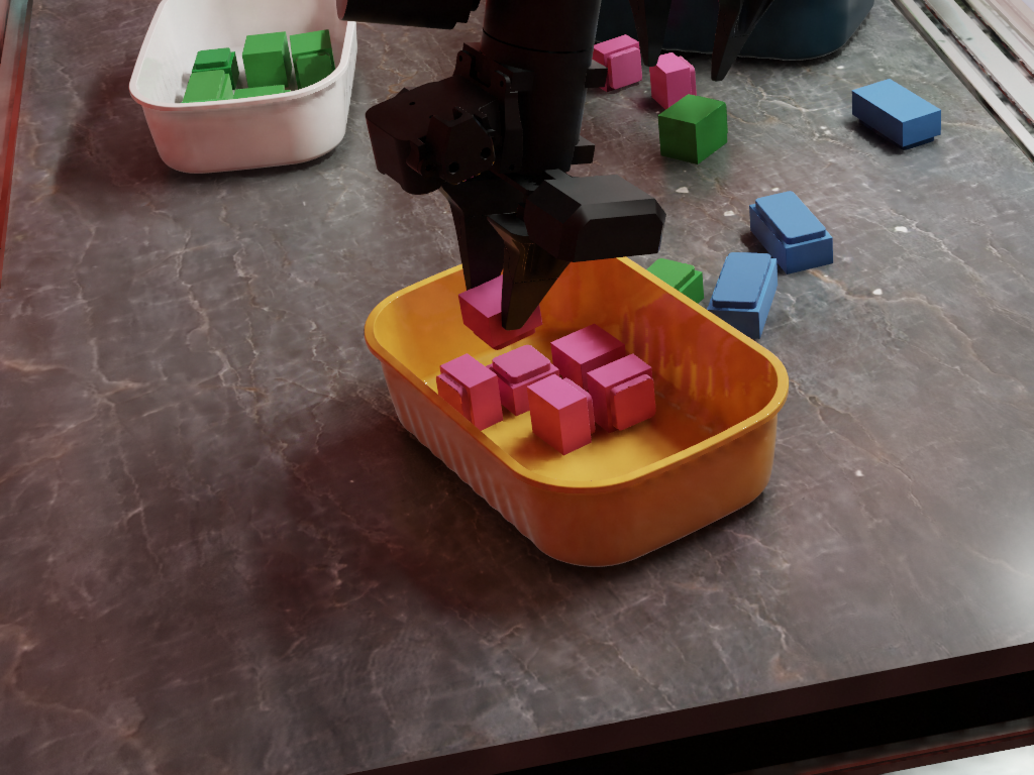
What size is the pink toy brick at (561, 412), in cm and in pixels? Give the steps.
Physical span ~ 4.5 cm
Edges: (557, 375), (567, 453)
Apparent span = sqrt((567 - 557)**2 + (453 - 375)**2) = 79 px
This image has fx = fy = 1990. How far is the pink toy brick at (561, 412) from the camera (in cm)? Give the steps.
Distance from the camera = focal length * physical span / apparent span = 1990 * 4.5 / 79 = 113.4 cm
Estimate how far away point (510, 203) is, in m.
1.072
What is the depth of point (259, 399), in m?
1.204
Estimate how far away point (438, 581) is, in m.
1.037
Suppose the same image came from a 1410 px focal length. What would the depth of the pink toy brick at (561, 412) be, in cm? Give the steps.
Distance from the camera = focal length * physical span / apparent span = 1410 * 4.5 / 79 = 80.3 cm
